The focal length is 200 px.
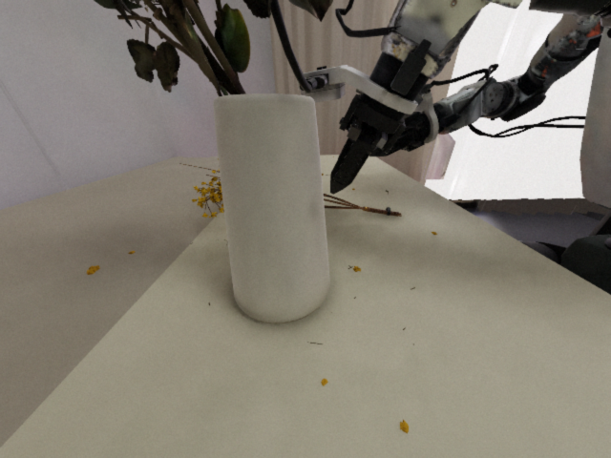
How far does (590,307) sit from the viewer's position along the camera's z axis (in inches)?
5.93

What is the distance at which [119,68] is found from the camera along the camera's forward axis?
562 millimetres

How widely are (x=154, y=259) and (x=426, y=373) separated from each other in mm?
257

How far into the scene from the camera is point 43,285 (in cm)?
18.0

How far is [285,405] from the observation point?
102mm

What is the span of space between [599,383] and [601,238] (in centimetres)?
36.6

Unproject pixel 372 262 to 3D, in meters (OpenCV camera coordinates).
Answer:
(0.068, 0.034, 0.201)

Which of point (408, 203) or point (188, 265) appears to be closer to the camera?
point (188, 265)

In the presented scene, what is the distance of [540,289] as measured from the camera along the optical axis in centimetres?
16.7

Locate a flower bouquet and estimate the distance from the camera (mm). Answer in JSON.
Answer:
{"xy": [217, 197], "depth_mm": 224}

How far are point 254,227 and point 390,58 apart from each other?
185 millimetres

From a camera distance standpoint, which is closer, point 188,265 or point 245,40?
point 245,40

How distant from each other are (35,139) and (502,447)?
737mm

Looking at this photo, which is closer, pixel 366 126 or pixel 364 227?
pixel 366 126

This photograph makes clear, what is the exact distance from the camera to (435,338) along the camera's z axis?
13.2 cm

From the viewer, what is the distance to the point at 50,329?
14.2 centimetres

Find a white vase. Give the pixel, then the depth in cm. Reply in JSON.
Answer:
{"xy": [288, 290], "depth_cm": 12.9}

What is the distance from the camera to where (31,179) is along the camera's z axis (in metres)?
0.38

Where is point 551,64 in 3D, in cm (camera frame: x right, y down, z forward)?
(40.7, -27.2, 32.7)
